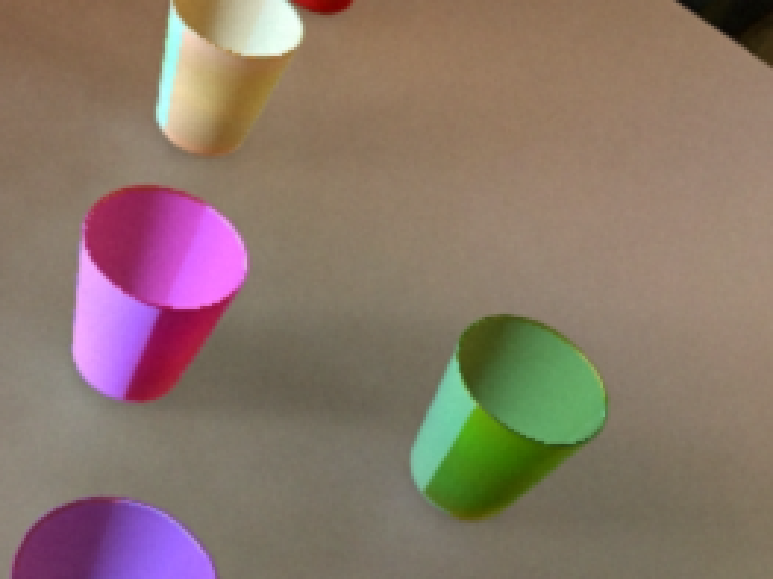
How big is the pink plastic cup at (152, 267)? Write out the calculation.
True size ≈ 9.9 cm
Opposite edges: (82, 373), (199, 198)
Size in pixels = √((199 − 82)² + (373 − 198)²) = 211 px
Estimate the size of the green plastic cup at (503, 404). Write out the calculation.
True size ≈ 9.9 cm
Opposite edges: (414, 477), (575, 346)
Size in pixels = √((575 − 414)² + (477 − 346)²) = 208 px
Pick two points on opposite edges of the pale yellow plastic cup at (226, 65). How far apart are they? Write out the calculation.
True size ≈ 6.6 cm
Opposite edges: (165, 57), (284, 73)
Size in pixels = √((284 − 165)² + (73 − 57)²) = 120 px
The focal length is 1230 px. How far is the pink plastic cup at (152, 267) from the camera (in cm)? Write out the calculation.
Distance from the camera = focal length × true size / size in pixels = 1230 × 9.9 / 211 = 57.7 cm
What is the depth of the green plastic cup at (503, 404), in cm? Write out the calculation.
Distance from the camera = focal length × true size / size in pixels = 1230 × 9.9 / 208 = 58.5 cm
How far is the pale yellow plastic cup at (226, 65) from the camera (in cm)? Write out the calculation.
Distance from the camera = focal length × true size / size in pixels = 1230 × 6.6 / 120 = 67.7 cm
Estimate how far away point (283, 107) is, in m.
0.777
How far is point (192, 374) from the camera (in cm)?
61.7
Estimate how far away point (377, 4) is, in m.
0.885
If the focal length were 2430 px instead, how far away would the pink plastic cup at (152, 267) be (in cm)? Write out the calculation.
Distance from the camera = focal length × true size / size in pixels = 2430 × 9.9 / 211 = 114.0 cm
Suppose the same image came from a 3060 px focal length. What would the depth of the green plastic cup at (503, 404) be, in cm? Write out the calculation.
Distance from the camera = focal length × true size / size in pixels = 3060 × 9.9 / 208 = 145.6 cm
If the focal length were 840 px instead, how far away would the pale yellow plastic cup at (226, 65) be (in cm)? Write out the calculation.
Distance from the camera = focal length × true size / size in pixels = 840 × 6.6 / 120 = 46.2 cm
